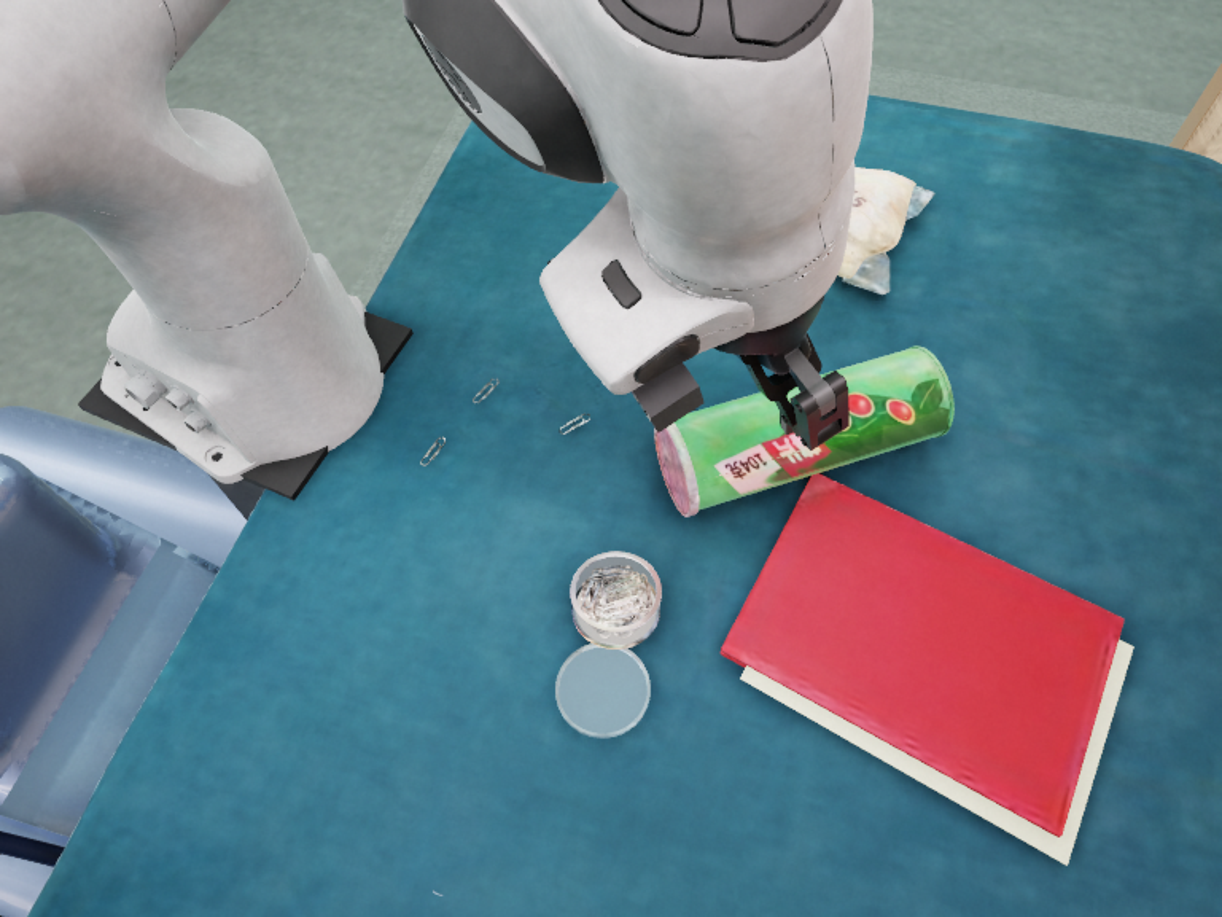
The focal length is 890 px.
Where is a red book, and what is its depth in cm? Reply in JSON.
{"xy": [888, 591], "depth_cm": 60.0}
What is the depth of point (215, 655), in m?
0.599
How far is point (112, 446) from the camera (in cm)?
109.9
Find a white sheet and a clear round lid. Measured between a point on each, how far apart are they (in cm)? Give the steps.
White sheet: pixel (821, 717), depth: about 56.3 cm
Clear round lid: pixel (610, 688), depth: about 58.0 cm
Difference across the image: about 13.4 cm
Depth difference = 58.0 - 56.3 = 1.7 cm
Total distance = sqrt(difference across the image^2 + depth difference^2) = sqrt(13.4^2 + 1.7^2) = 13.5 cm
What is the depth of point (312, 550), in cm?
63.7
